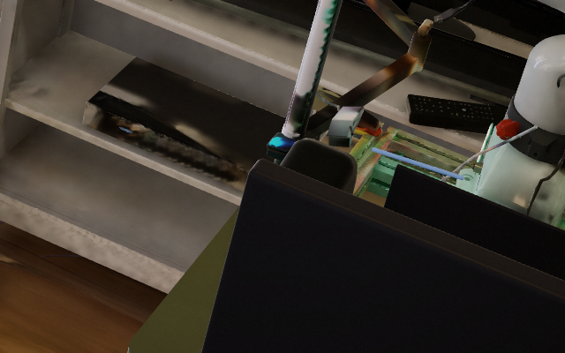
**I want to know how far the flat black box at 177,124 is from the camera. Give it in m.**
about 3.45 m

**What's farther from the viewpoint: the point at 287,160 or the point at 232,301?**
the point at 287,160

**closer one? the point at 163,204 / the point at 455,257**
the point at 455,257

**The point at 527,237 — depth? Give it in m.**
about 2.31 m

**What is the depth value of the point at 520,168? Give it in m.**
about 2.53 m

